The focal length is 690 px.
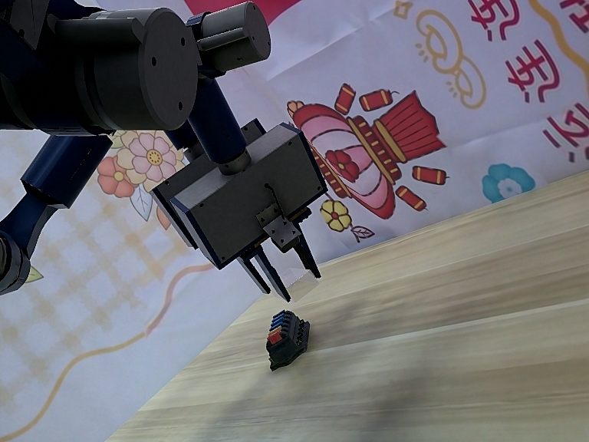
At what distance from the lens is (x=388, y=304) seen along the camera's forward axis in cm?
82.3

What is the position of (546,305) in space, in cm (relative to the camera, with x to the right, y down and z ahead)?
(21.4, 7.2, 58.4)

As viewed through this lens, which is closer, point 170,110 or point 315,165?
point 170,110

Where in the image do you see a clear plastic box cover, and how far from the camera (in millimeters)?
[302, 284], 822 millimeters

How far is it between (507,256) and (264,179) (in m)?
0.271

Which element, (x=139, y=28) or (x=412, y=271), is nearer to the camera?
(x=139, y=28)

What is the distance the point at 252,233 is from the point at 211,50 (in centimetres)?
21.2

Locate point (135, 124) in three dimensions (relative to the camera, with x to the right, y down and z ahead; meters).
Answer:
(-0.082, -0.050, 0.356)

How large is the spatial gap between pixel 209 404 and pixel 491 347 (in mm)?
442

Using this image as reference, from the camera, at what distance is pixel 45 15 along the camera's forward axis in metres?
0.328

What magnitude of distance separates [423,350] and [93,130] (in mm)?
402

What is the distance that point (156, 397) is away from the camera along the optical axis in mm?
1087

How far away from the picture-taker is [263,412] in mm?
758

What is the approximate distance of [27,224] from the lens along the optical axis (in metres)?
0.728

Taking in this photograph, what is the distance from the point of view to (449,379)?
57.3 cm

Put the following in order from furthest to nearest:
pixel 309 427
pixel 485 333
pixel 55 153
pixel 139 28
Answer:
pixel 55 153 > pixel 309 427 > pixel 485 333 > pixel 139 28

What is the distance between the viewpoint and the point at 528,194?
0.871 meters

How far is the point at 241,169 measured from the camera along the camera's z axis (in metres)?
0.718
